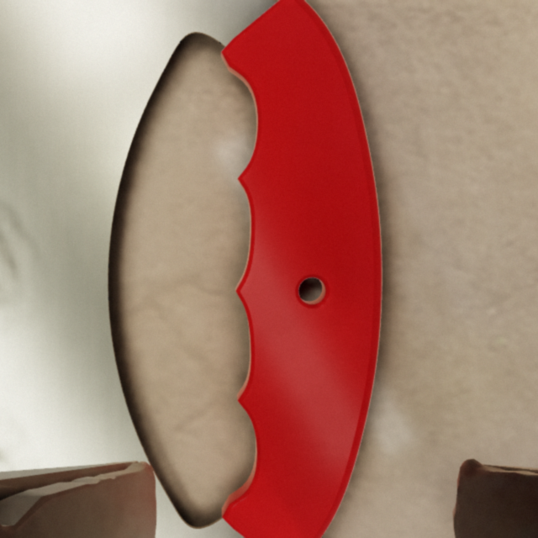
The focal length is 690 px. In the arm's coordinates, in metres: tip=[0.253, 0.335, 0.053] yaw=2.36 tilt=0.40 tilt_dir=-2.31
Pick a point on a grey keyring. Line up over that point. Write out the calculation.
Grey keyring: at (80, 92)
Where the gripper would land: (285, 373)
Gap right in the image ≈ -0.042 m
Gap up in the image ≈ 0.057 m
Image right, in the arm's axes = (cos(yaw), sin(yaw)) = (cos(2.36), sin(2.36)) = (-0.710, 0.704)
Image up, in the arm's axes = (-sin(yaw), cos(yaw)) = (-0.704, -0.710)
Move = gap right × image right + gap up × image up = -0.042 × (-0.710, 0.704) + 0.057 × (-0.704, -0.710) = (-0.010, -0.070) m
New position = tip + move = (0.253, 0.335) + (-0.010, -0.070) = (0.243, 0.265) m
Distance to move = √((-0.010)² + (-0.070)²) = 0.071 m
Already lined up (within 0.02 m)? 0.071 ≥ 0.02, so no
